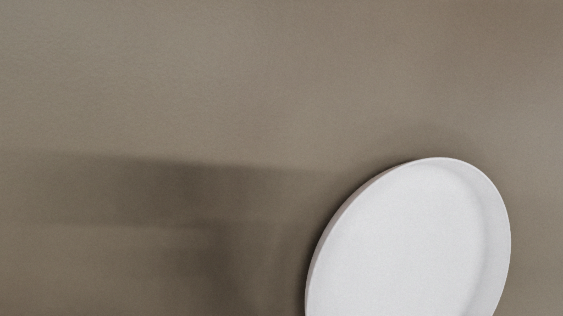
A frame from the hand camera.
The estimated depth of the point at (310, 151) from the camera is 0.193 metres.
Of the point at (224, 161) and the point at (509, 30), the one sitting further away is the point at (509, 30).
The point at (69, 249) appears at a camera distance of 0.154 metres.
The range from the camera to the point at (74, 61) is 0.142 metres.
